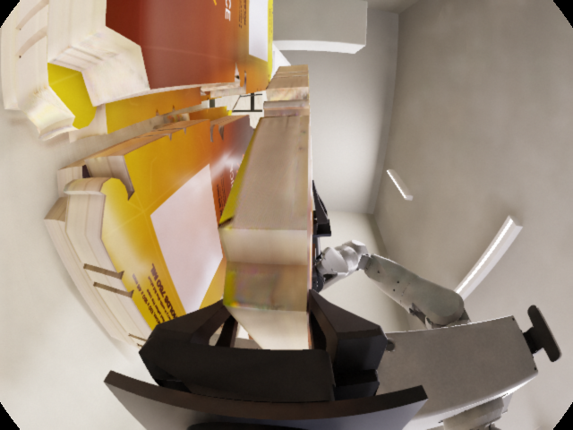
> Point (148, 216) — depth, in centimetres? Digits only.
15.1
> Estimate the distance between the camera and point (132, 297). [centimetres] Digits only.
13.1
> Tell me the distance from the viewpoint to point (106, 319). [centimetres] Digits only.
16.4
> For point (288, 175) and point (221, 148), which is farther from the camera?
point (221, 148)
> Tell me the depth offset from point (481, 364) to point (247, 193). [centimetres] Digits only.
-15.2
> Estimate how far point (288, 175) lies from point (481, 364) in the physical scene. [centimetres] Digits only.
51.6
